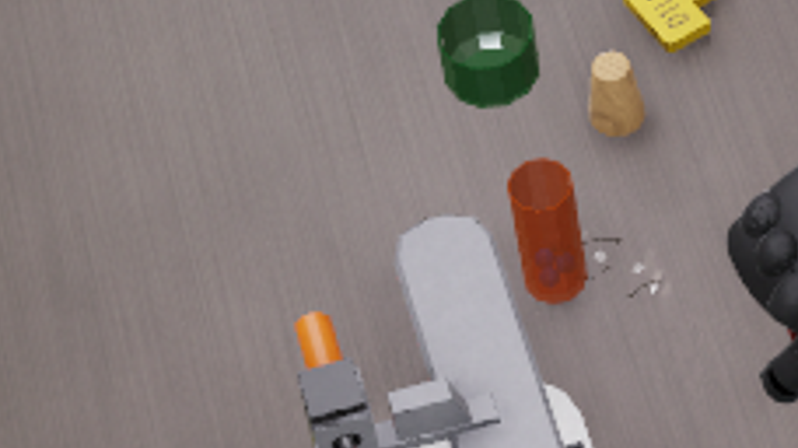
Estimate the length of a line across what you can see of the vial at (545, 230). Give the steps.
True size ≈ 3.8 cm
Endpoints: (514, 237), (580, 224)
Apparent size = √((580 − 514)² + (237 − 224)²) = 67 px
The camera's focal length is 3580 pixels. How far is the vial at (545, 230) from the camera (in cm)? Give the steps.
Depth = focal length × true size ÷ apparent size = 3580 × 3.8 ÷ 67 = 203.0 cm
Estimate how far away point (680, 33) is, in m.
2.135
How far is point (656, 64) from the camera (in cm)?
213.7
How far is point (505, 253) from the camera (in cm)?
207.0
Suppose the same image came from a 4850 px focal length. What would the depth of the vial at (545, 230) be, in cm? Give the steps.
Depth = focal length × true size ÷ apparent size = 4850 × 3.8 ÷ 67 = 275.1 cm
